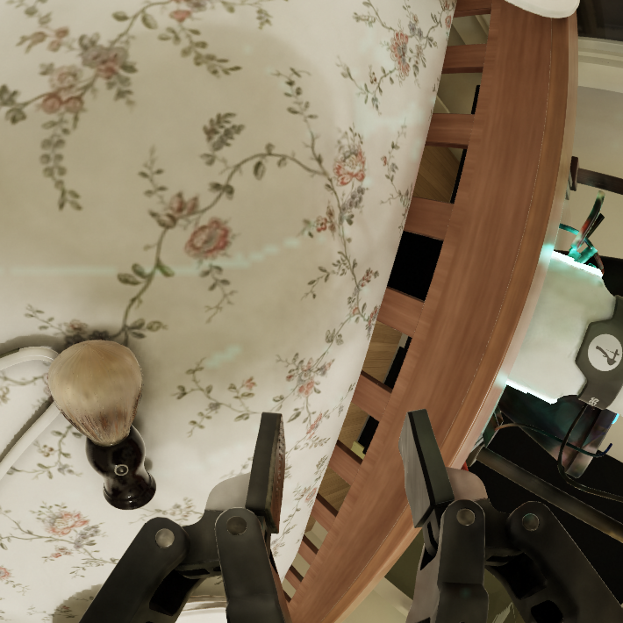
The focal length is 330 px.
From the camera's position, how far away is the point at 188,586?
2.60 inches

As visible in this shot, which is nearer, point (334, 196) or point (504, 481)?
point (334, 196)

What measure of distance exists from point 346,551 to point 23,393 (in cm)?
41.1

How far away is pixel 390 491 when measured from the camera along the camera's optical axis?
1.025 feet

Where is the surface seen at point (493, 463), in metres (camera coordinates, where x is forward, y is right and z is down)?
(0.498, 0.340, 0.287)

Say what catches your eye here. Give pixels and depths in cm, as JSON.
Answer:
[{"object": "thin white curved rod", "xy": [53, 410], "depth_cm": 13.5}, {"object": "shaving brush", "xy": [90, 368], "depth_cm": 12.5}]

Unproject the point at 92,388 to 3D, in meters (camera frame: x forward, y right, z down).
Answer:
(0.121, -0.099, 0.035)

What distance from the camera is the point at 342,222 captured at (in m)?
0.219

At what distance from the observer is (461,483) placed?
7.9 cm

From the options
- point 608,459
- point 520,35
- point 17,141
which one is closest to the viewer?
point 17,141

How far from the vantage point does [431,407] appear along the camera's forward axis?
0.942 feet

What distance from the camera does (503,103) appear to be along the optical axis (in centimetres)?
22.8

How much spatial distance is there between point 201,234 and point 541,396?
355 millimetres

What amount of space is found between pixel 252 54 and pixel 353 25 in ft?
0.270

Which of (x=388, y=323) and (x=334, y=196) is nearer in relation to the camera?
(x=334, y=196)

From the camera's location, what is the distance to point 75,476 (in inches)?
6.17

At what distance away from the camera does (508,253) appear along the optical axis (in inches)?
9.33

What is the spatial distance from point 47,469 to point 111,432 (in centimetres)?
8.0
